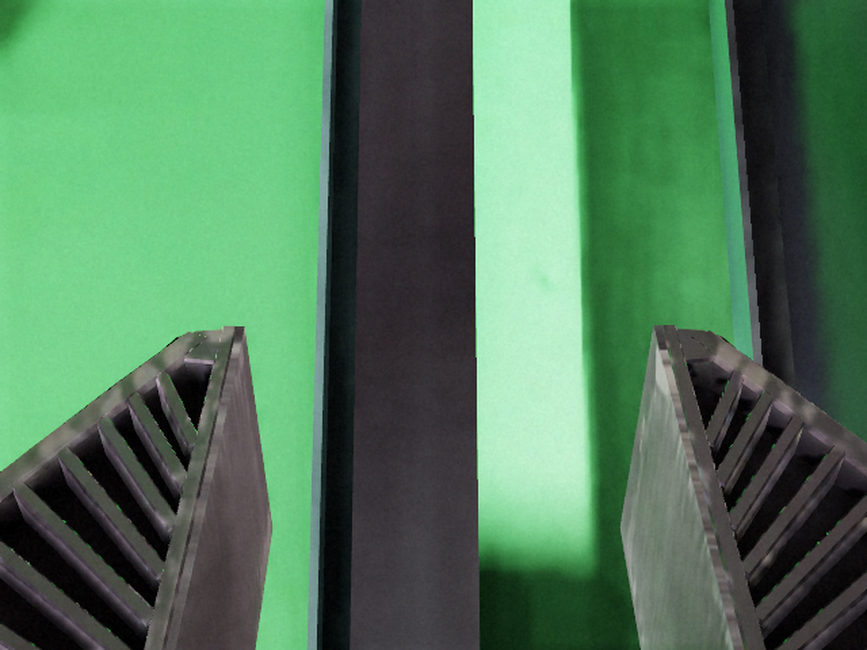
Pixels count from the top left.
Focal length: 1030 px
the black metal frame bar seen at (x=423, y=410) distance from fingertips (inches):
0.9
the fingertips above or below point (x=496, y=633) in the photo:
above
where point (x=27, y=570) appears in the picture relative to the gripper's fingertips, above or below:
below
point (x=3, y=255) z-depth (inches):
6.5
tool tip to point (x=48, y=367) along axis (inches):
2.1
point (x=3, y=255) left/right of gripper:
left
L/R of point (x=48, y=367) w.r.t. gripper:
left
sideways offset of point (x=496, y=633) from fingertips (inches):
0.3 to the right
